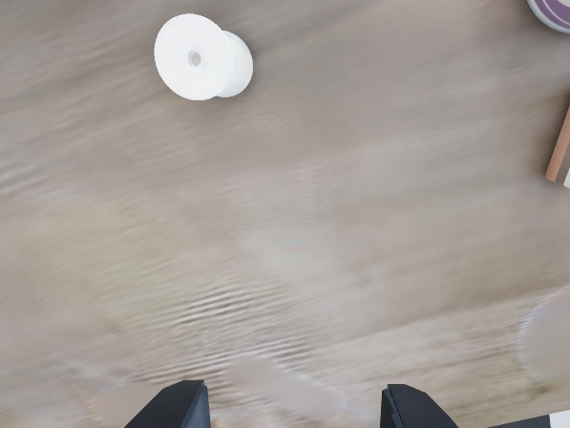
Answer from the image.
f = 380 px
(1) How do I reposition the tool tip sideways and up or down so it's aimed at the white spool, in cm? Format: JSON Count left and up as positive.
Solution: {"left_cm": 3.6, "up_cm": 10.5}
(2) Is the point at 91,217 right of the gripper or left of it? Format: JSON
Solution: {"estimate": "left"}
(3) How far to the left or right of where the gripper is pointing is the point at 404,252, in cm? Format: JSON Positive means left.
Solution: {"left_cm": -6.0}
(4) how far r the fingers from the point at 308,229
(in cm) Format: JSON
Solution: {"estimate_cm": 11.8}
